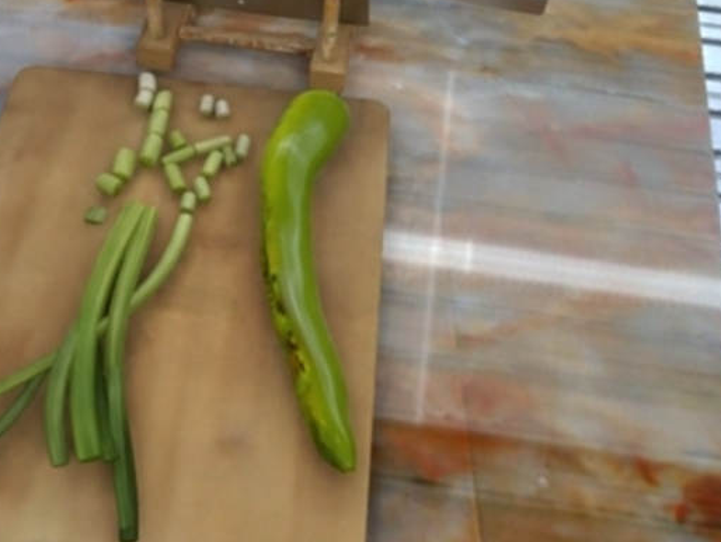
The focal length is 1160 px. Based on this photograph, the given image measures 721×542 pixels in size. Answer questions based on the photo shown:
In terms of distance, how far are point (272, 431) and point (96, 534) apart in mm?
97

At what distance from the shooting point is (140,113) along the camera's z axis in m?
0.703

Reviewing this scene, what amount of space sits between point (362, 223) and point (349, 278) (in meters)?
0.043

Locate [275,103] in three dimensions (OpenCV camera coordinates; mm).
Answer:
(-53, -104, 721)

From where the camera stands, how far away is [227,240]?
63.9cm

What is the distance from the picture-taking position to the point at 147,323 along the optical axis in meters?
0.595

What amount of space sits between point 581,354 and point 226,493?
21.5cm

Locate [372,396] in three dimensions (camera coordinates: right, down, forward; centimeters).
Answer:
(0.6, 6.3, 57.9)

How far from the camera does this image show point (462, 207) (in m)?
0.702

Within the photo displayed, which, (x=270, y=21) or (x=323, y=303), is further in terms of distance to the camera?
(x=270, y=21)

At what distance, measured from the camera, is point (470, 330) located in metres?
0.638

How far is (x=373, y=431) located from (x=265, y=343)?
0.071m

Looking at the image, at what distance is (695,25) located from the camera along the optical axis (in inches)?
33.46

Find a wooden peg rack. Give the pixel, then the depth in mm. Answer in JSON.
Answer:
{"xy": [156, 30], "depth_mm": 747}

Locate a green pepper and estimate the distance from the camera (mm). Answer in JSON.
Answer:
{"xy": [284, 173], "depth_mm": 631}

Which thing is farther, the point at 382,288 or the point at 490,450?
the point at 382,288

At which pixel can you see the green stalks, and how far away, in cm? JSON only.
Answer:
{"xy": [82, 364], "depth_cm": 54.6}

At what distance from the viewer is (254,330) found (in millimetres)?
599

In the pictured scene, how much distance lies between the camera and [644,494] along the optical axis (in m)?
0.579

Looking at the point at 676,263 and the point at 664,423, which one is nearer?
the point at 664,423
